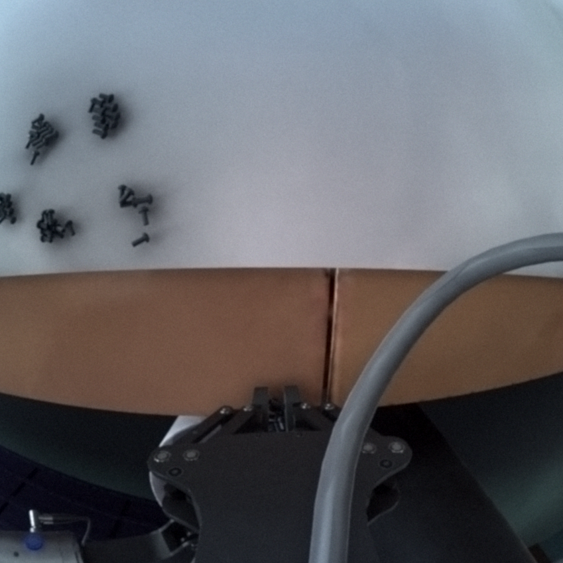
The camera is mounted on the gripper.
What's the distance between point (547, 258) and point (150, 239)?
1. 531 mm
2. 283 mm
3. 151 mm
3

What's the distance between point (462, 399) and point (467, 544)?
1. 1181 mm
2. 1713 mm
1

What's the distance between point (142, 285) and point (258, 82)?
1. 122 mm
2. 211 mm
1

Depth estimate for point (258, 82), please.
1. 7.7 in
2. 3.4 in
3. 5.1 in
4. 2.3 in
3

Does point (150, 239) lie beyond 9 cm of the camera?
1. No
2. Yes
2

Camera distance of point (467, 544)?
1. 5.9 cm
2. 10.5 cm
2

